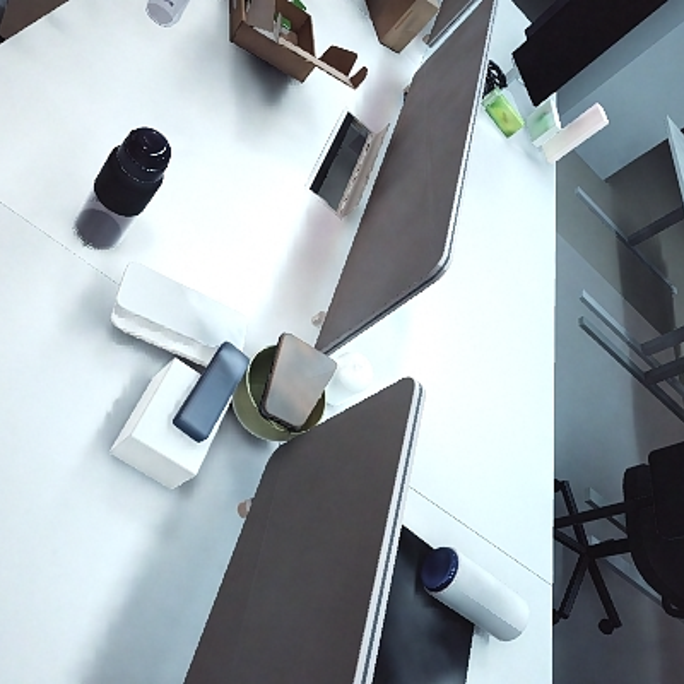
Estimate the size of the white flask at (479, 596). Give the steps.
Real span ≈ 20.1 cm
Edges: (425, 560), (526, 627)
Span in pixels = √((526 − 425)² + (627 − 560)²) = 121 px
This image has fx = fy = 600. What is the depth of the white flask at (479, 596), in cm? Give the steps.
Distance from the camera = focal length × real span / span in pixels = 600 × 20.1 / 121 = 99.7 cm
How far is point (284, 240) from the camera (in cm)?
118.9
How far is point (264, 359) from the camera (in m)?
0.972
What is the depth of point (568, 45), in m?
2.043
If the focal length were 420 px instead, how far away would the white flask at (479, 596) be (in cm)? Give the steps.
Distance from the camera = focal length × real span / span in pixels = 420 × 20.1 / 121 = 69.8 cm
